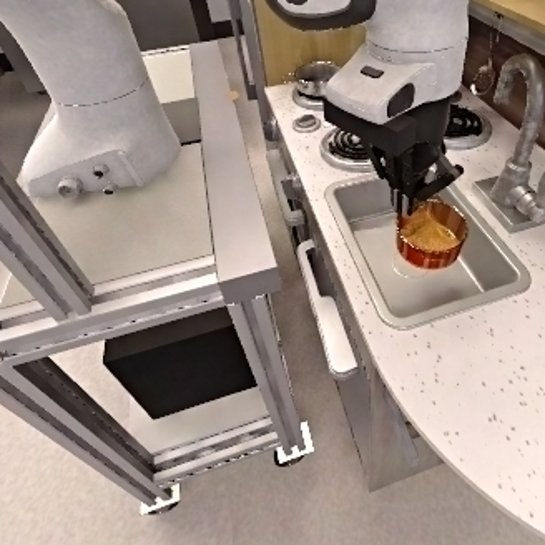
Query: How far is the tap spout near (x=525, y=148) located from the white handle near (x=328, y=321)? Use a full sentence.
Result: From the tap spout near (x=525, y=148) to the white handle near (x=328, y=321) it is 13.7in.
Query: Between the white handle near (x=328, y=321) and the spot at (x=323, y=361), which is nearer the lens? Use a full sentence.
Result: Of the spot at (x=323, y=361) and the white handle near (x=328, y=321), the lower depth value goes to the white handle near (x=328, y=321).
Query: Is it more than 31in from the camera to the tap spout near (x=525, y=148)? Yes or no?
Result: No
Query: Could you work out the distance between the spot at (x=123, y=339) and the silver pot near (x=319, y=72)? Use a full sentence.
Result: The vector from the spot at (x=123, y=339) to the silver pot near (x=319, y=72) has a length of 23.3in.
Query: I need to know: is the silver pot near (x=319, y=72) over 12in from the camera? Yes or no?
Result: Yes
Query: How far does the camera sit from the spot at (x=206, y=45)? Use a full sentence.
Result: In this image, the depth of the spot at (x=206, y=45) is roughly 32.0in.
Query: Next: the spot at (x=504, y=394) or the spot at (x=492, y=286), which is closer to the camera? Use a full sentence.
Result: Between the spot at (x=504, y=394) and the spot at (x=492, y=286), the one that comes first in depth is the spot at (x=504, y=394).
